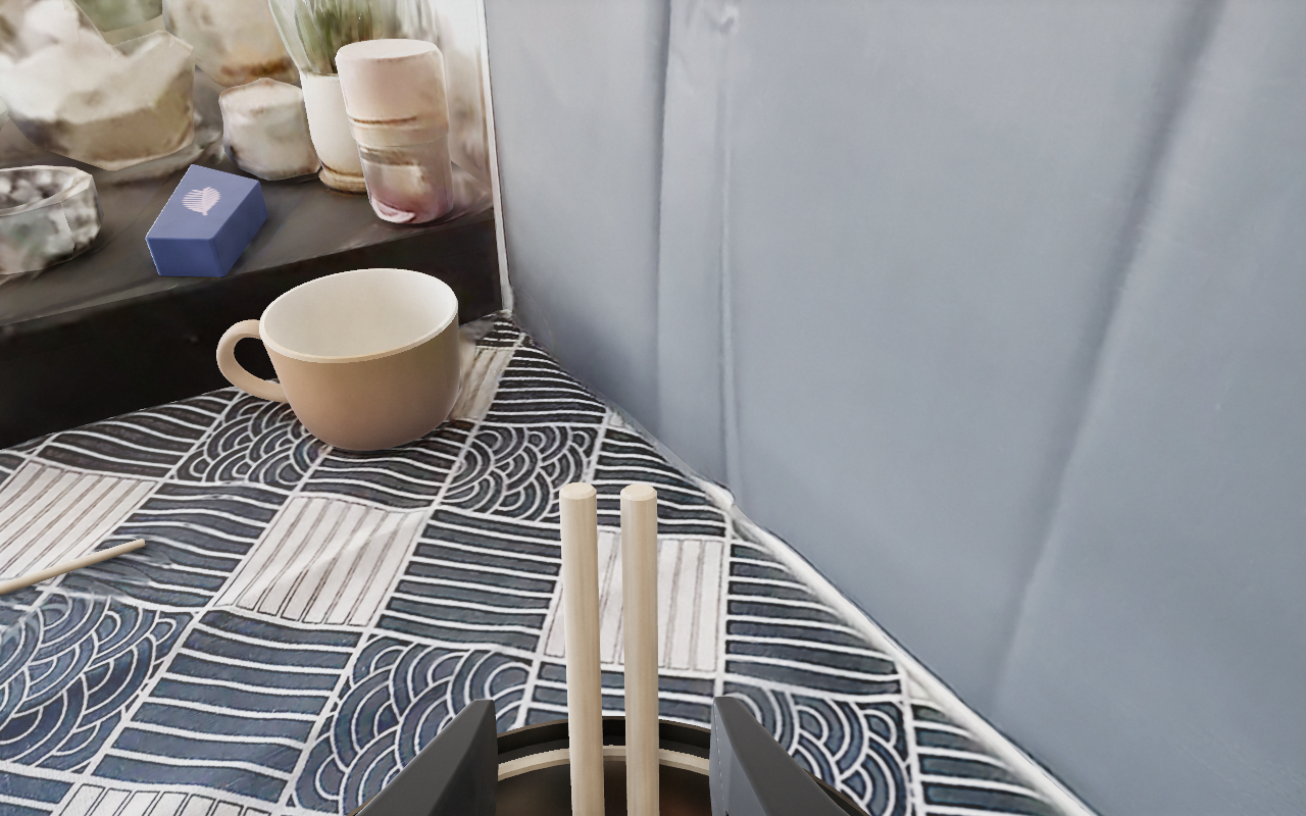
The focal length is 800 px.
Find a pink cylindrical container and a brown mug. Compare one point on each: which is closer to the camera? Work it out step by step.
Pink cylindrical container: pixel (393, 154), depth ≈ 50.5 cm
Brown mug: pixel (385, 390), depth ≈ 41.0 cm
Compare the depths: 41.0 < 50.5
Answer: brown mug
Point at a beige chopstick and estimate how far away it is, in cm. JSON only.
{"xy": [648, 730], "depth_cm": 12.1}
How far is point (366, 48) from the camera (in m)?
0.495
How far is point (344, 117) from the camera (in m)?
0.547
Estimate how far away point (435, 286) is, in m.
0.464
